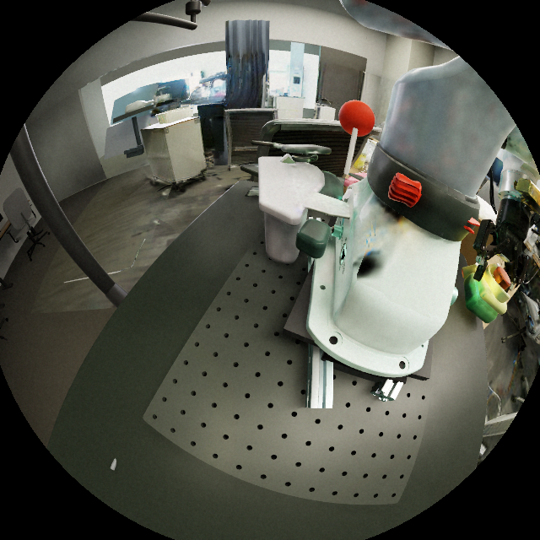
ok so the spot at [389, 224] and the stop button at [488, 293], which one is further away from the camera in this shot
stop button at [488, 293]
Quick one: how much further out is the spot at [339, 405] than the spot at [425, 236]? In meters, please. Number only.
0.043
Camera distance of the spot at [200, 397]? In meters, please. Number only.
0.164
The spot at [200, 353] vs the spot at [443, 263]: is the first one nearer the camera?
no
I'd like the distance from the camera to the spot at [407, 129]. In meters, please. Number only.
0.096
